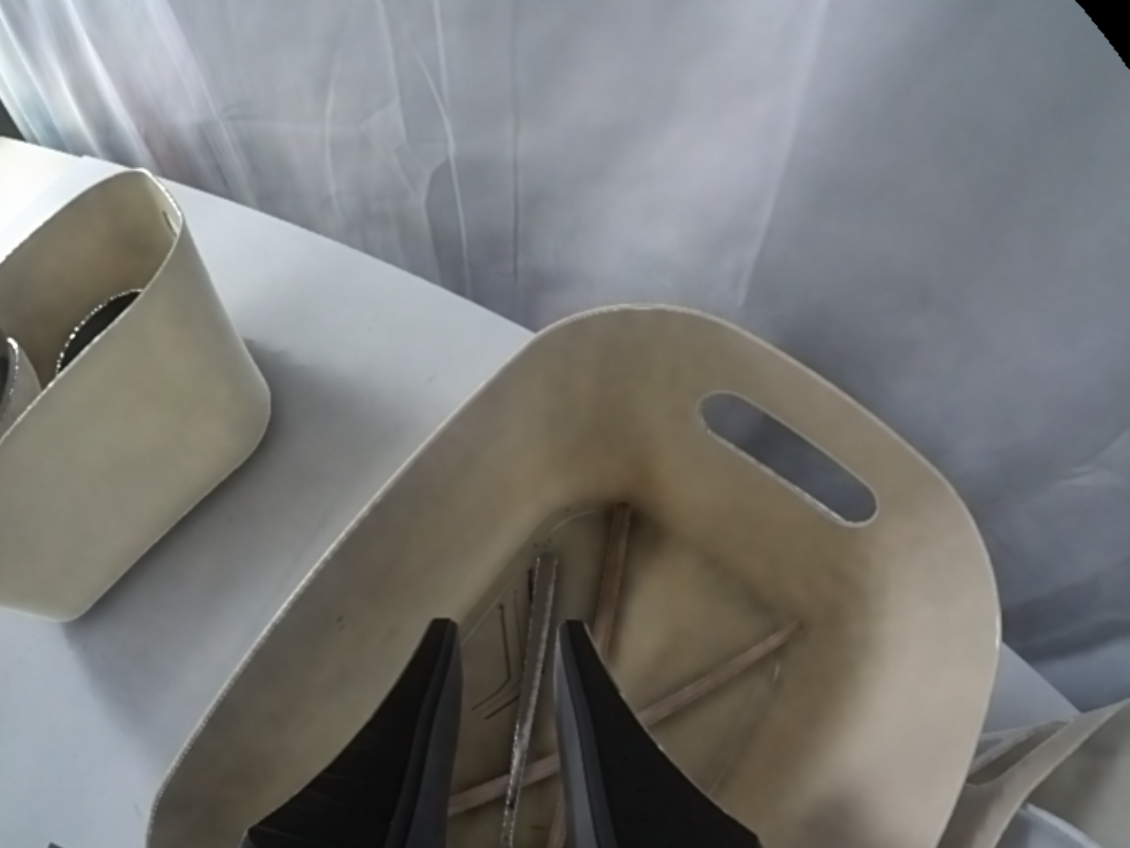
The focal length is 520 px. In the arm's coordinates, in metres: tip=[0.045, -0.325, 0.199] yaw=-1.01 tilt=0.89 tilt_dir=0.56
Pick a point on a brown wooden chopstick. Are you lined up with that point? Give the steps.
Brown wooden chopstick: pixel (609, 588)
Going straight down, the gripper lands at: (510, 673)
Error right in the image: about 0.047 m
Error up in the image: about 0.039 m
Image right, in the arm's axes = (cos(yaw), sin(yaw)) = (cos(-1.01), sin(-1.01)) = (0.532, -0.847)
Image up, in the arm's axes = (-sin(yaw), cos(yaw)) = (0.847, 0.532)
Move = error right * image right + error up * image up = 0.047 * (0.532, -0.847) + 0.039 * (0.847, 0.532) = (0.058, -0.019) m
New position = tip + move = (0.045, -0.325) + (0.058, -0.019) = (0.103, -0.344) m
Length of the move = sqrt(0.058^2 + (-0.019)^2) = 0.061 m
Lined up (within 0.02 m)? 0.061 >= 0.02, so no
